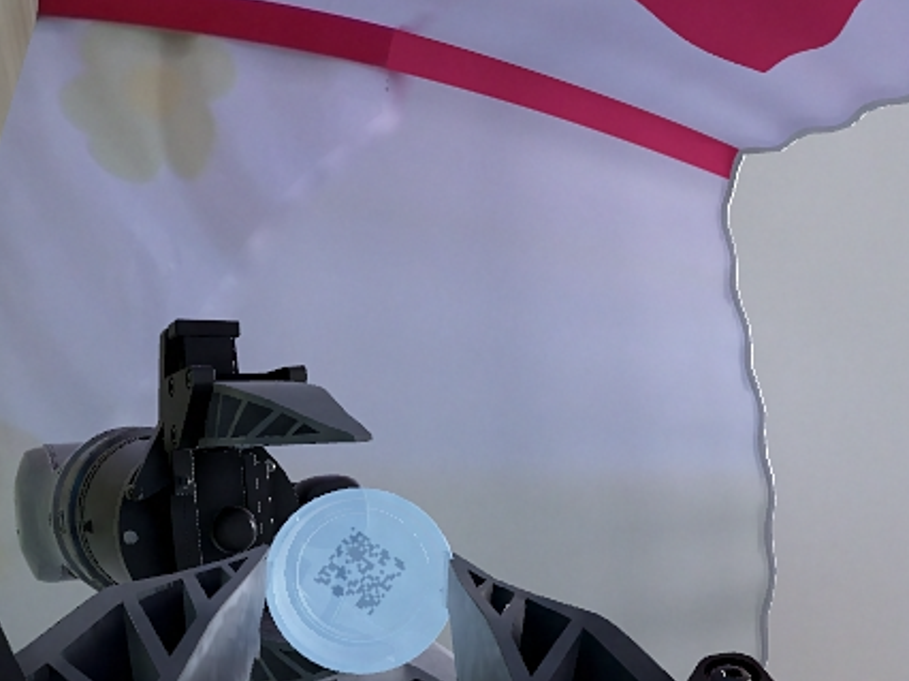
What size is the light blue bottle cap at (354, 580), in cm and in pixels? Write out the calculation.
Physical span ≈ 3.1 cm
Opposite edges: (267, 574), (447, 587)
Span in the image = sqrt((447 - 267)^2 + (587 - 574)^2) = 180 px
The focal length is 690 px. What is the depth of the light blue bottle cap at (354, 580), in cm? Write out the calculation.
Distance from the camera = focal length * physical span / span in the image = 690 * 3.1 / 180 = 11.9 cm
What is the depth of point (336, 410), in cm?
16.4
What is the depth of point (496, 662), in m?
0.073
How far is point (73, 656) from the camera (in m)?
0.066
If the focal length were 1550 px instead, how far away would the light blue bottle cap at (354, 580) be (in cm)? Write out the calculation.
Distance from the camera = focal length * physical span / span in the image = 1550 * 3.1 / 180 = 26.7 cm
